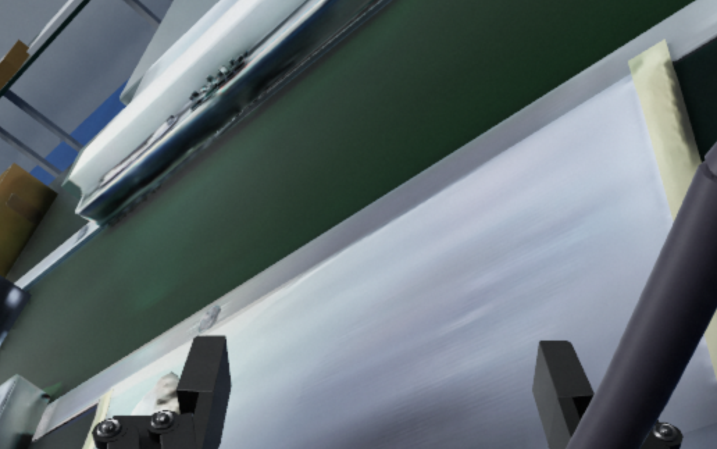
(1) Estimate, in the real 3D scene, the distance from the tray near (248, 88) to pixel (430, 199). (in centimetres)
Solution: Approximately 41.0 centimetres.
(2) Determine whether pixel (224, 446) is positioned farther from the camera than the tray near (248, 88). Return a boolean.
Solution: false
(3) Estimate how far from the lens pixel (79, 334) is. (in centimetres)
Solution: It's about 78.9 centimetres away.
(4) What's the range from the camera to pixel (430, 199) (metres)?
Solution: Roughly 0.456 metres from the viewpoint.
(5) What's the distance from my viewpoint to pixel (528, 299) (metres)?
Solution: It's about 0.348 metres away.
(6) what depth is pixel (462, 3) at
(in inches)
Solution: I'd estimate 24.3 inches.
